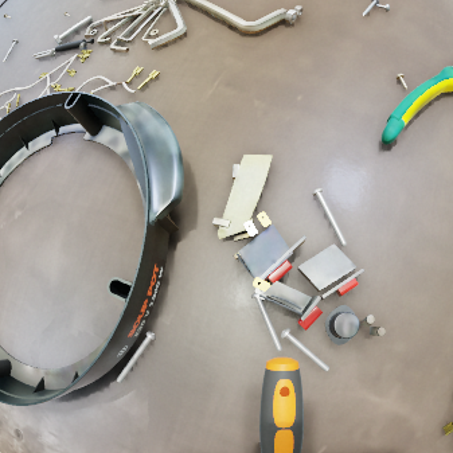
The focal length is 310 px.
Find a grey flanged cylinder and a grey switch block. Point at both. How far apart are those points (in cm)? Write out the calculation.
Grey flanged cylinder: at (343, 330), depth ≈ 16.9 cm
Grey switch block: at (274, 252), depth ≈ 17.3 cm
Gap across the image ≈ 5.9 cm
Depth gap = 17.3 − 16.9 = 0.4 cm
Total distance = √(gap across the image² + depth gap²) = √(5.9² + 0.4²) = 5.9 cm
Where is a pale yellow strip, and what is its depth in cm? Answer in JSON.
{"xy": [239, 210], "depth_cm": 19.2}
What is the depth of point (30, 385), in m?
0.17
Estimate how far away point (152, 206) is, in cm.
15.4
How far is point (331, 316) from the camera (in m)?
0.18
